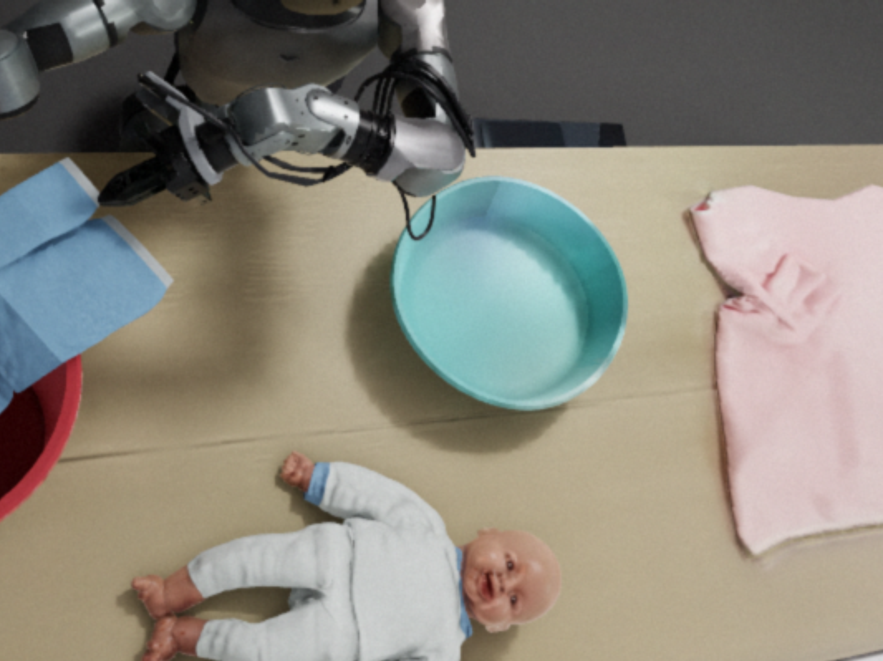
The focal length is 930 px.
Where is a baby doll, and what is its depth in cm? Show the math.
Pixel: (366, 569)
Endpoints: (195, 556), (554, 556)
Apparent size = 554 − 195 = 359 px
Actual size ≈ 42.6 cm
Depth = focal length × actual size / apparent size = 930 × 42.6 / 359 = 110.4 cm
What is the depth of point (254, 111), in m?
0.846
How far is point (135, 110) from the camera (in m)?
1.317
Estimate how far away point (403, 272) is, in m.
1.276
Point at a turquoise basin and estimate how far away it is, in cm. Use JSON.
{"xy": [496, 255], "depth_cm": 135.0}
